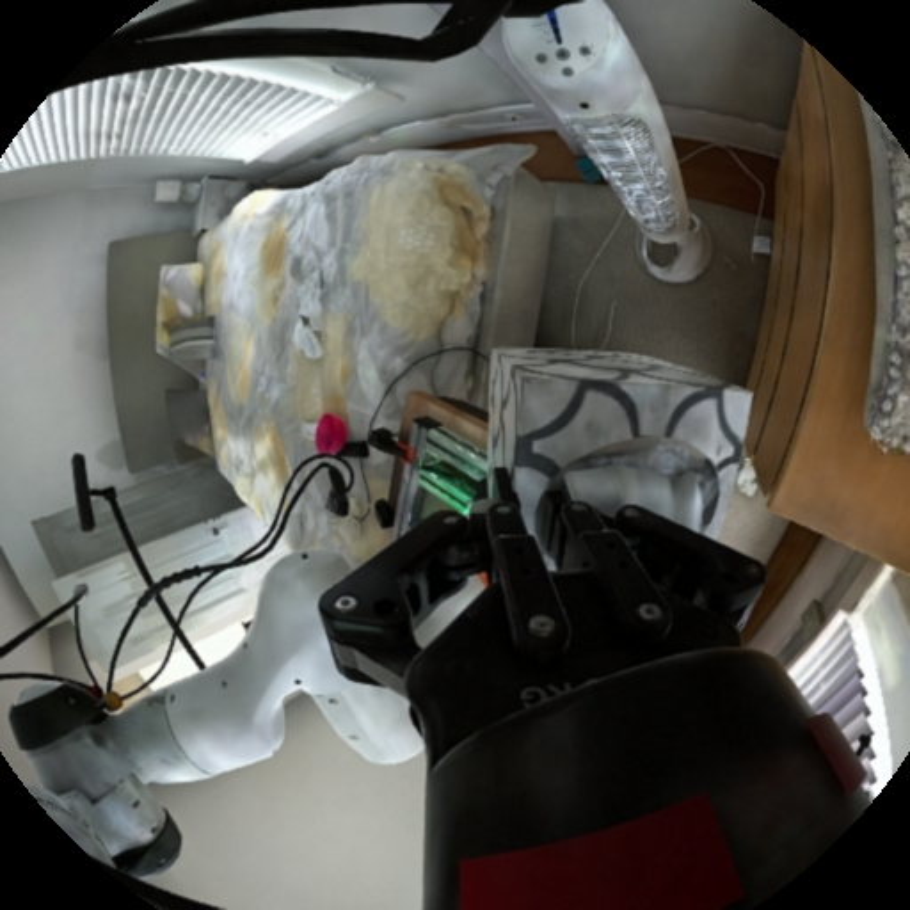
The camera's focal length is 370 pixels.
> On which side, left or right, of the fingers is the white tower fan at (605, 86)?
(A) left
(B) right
B
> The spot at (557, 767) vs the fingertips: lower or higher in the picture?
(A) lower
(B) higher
A
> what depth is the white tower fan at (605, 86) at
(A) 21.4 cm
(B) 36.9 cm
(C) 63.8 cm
A
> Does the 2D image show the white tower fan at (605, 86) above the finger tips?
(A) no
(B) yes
B
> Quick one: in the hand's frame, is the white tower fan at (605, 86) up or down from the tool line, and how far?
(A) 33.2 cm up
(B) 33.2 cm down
A
